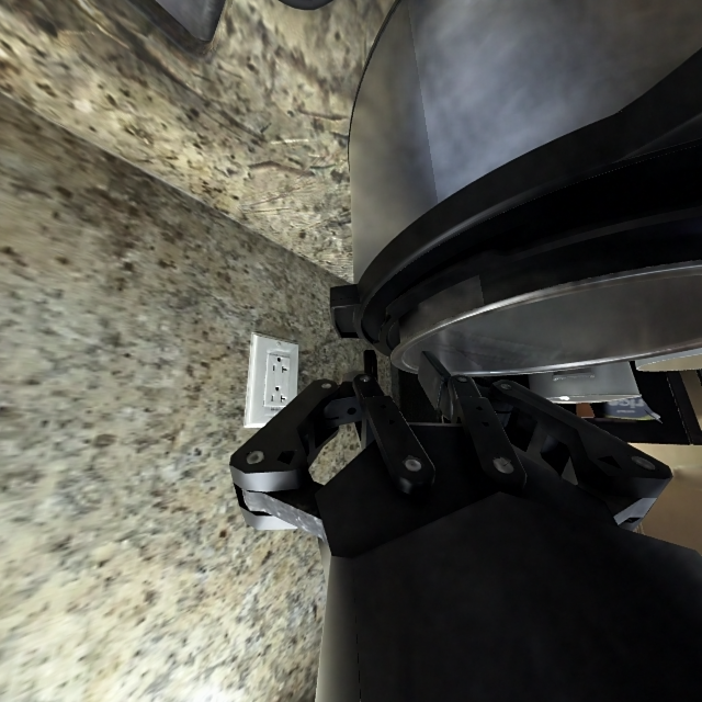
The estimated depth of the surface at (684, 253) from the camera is 8 cm.
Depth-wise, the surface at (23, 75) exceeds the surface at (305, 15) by 3 cm.
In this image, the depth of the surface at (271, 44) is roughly 18 cm.
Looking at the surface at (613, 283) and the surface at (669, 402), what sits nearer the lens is the surface at (613, 283).
